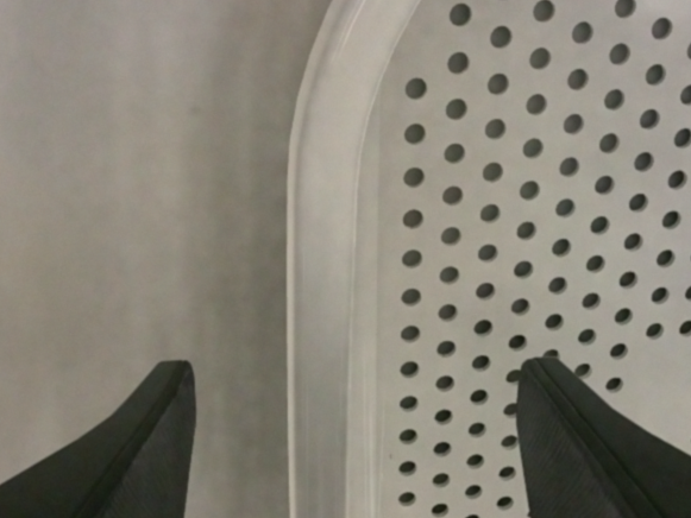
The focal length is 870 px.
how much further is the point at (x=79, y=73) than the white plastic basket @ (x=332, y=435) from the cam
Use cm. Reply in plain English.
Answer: Seen from the camera, the point at (x=79, y=73) lies further off than the white plastic basket @ (x=332, y=435) by about 5.3 centimetres.
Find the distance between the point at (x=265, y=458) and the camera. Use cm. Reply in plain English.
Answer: The depth of the point at (x=265, y=458) is 26.6 centimetres.
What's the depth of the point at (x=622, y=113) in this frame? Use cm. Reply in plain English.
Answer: The point at (x=622, y=113) sits 23.0 centimetres from the camera.
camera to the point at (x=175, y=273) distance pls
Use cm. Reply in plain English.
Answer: Measured from the camera, the point at (x=175, y=273) is 23.4 centimetres away.
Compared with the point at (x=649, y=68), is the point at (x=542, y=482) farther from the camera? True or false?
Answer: False.
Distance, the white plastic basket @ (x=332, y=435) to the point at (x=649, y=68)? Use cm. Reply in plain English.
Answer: From the white plastic basket @ (x=332, y=435) to the point at (x=649, y=68) it is 14.1 centimetres.
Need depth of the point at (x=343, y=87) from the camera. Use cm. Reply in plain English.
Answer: Seen from the camera, the point at (x=343, y=87) lies at a depth of 12.7 centimetres.
